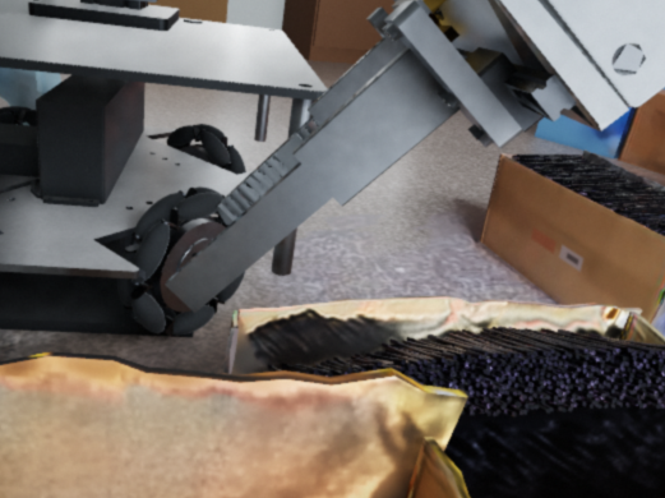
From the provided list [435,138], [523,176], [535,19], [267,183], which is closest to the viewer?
[535,19]

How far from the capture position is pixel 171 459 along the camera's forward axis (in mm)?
172

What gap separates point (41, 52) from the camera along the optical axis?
0.456m

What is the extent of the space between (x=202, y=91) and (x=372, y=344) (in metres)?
1.656

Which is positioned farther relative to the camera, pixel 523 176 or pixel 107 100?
pixel 523 176

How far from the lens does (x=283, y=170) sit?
224 mm

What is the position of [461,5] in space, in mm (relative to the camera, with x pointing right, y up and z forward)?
(29, 55, 128)

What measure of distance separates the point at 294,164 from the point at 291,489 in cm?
11.5

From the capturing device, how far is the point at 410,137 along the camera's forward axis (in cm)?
14.6

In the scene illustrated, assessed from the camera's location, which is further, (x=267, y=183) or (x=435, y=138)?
(x=435, y=138)

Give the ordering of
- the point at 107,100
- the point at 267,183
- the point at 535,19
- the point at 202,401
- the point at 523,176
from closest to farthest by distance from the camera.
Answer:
the point at 535,19 → the point at 202,401 → the point at 267,183 → the point at 107,100 → the point at 523,176

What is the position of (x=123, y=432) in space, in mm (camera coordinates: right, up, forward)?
(-62, -53, 167)

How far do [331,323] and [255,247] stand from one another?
0.321m

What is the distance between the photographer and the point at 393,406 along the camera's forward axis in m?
0.174

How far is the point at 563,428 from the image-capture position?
411mm

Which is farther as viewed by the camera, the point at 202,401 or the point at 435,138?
the point at 435,138

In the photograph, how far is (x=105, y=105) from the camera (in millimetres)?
600

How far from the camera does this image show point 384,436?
0.587ft

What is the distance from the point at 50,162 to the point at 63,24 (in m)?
0.164

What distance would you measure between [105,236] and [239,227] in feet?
1.528

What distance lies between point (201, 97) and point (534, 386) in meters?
1.675

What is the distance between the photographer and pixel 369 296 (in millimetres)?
840

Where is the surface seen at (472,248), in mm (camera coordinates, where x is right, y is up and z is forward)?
(250, 5, 1058)
